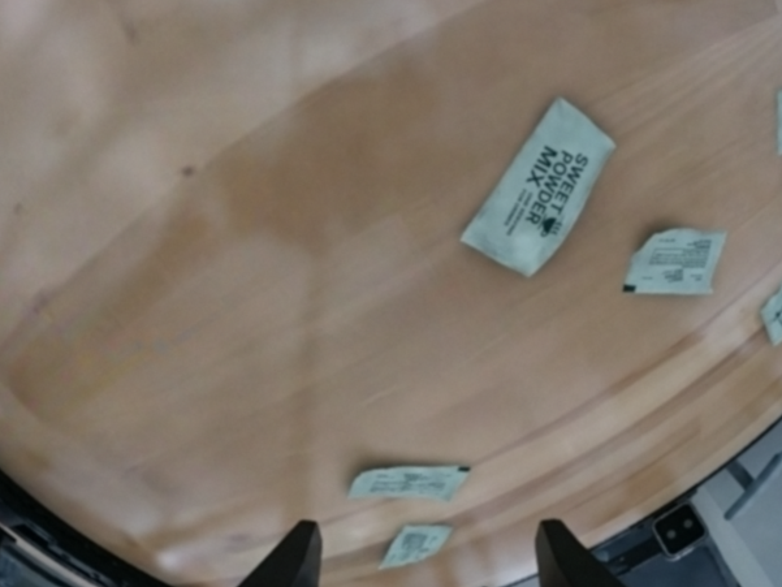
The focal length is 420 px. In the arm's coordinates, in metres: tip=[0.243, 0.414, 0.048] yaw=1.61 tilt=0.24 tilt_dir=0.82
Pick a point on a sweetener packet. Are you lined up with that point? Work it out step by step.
Sweetener packet: at (420, 536)
Going straight down, the gripper lands at: (391, 338)
Gap right in the image ≈ 0.010 m
Gap up in the image ≈ -0.165 m
Image right, in the arm's axes = (cos(yaw), sin(yaw)) = (cos(1.61), sin(1.61)) = (-0.039, 0.999)
Image up, in the arm's axes = (-sin(yaw), cos(yaw)) = (-0.999, -0.039)
Move = gap right × image right + gap up × image up = 0.010 × (-0.039, 0.999) + (-0.165) × (-0.999, -0.039) = (0.164, 0.016) m
New position = tip + move = (0.243, 0.414) + (0.164, 0.016) = (0.407, 0.430) m
Length of the move = √(0.164² + 0.016²) = 0.165 m
Lined up (within 0.02 m)? 0.165 ≥ 0.02, so no
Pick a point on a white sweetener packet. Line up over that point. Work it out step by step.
White sweetener packet: at (564, 177)
Going straight down, the gripper lands at: (391, 338)
Gap right in the image ≈ 0.061 m
Gap up in the image ≈ 0.062 m
Image right, in the arm's axes = (cos(yaw), sin(yaw)) = (cos(1.61), sin(1.61)) = (-0.039, 0.999)
Image up, in the arm's axes = (-sin(yaw), cos(yaw)) = (-0.999, -0.039)
Move = gap right × image right + gap up × image up = 0.061 × (-0.039, 0.999) + 0.062 × (-0.999, -0.039) = (-0.064, 0.059) m
New position = tip + move = (0.243, 0.414) + (-0.064, 0.059) = (0.179, 0.473) m
Length of the move = √((-0.064)² + 0.059²) = 0.087 m
Lined up before moving (within 0.02 m)? 0.087 ≥ 0.02, so no
